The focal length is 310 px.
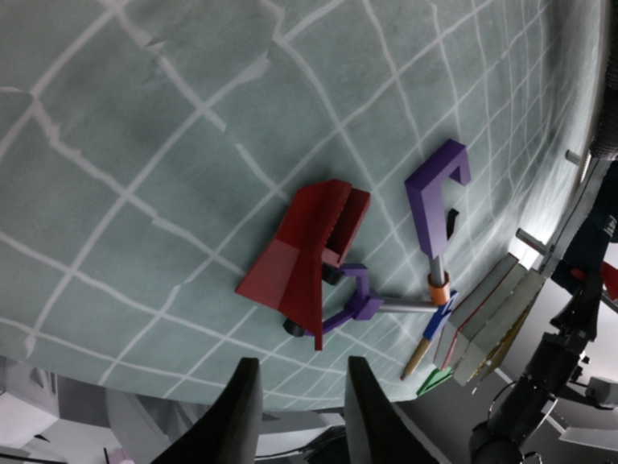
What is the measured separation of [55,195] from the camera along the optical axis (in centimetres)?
7.7

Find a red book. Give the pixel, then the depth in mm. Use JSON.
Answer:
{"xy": [449, 335], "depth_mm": 453}

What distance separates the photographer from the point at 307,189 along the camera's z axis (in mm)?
135

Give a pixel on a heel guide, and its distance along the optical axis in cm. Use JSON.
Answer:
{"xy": [328, 229], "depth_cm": 12.0}

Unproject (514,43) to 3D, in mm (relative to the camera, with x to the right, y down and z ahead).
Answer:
(159, -146, 172)

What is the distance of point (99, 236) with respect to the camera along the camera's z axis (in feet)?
0.310

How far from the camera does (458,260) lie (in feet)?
1.021

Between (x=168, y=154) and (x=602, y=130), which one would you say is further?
(x=602, y=130)

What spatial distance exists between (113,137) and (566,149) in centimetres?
65.6

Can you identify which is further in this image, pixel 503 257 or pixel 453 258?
pixel 503 257

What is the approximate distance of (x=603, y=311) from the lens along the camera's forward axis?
2.831ft

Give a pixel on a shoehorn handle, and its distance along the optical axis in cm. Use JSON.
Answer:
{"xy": [432, 327], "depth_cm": 38.1}

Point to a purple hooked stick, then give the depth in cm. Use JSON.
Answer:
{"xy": [422, 206], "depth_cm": 18.1}

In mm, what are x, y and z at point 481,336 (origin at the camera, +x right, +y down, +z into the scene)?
(257, 155, 396)

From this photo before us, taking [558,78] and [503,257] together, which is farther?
[503,257]

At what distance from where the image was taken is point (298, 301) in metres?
0.142

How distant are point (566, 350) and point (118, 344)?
1.244 feet

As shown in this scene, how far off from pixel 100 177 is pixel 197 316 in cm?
8.4

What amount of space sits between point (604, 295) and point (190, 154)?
53.7cm

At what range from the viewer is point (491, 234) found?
32.1 cm

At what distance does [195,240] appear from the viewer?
0.395ft
